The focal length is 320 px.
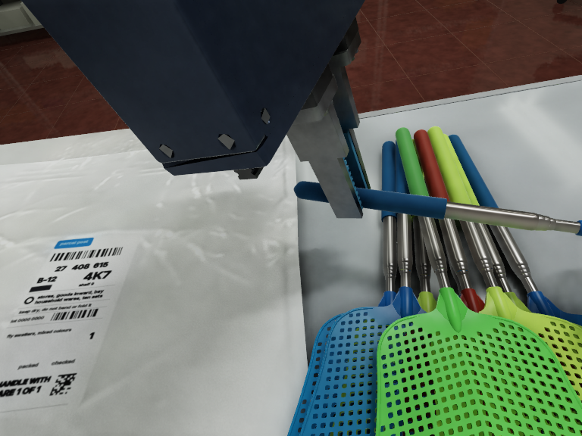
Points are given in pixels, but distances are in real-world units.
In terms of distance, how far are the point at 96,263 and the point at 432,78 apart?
1846mm

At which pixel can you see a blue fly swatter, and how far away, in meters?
(390,312), 0.198 meters

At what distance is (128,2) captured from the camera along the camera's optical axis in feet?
0.223

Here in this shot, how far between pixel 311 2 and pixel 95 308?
9.33 inches

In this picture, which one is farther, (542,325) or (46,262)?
(46,262)

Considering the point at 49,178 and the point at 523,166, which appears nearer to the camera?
the point at 523,166

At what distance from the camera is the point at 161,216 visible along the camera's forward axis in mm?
283

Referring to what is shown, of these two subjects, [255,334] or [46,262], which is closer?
[255,334]

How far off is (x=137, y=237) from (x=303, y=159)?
0.567 ft

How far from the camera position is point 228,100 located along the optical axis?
0.079 meters

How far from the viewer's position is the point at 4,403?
0.200 metres

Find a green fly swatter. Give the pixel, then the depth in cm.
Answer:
[455, 310], 18.1 cm

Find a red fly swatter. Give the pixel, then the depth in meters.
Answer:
[470, 295], 0.192 meters

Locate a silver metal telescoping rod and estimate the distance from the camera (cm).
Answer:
(505,214), 17.4 cm

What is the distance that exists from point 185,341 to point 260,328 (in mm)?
49

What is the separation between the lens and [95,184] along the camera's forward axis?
0.323 metres

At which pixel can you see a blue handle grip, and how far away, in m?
[421, 203], 0.187 m

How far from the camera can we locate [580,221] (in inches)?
6.51

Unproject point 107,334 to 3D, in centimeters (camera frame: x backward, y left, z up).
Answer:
(-21.9, 12.4, -7.9)

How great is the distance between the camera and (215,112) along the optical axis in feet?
0.273

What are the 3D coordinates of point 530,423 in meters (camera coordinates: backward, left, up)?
(-0.149, -0.110, -0.095)

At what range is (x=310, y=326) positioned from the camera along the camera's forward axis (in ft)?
0.703
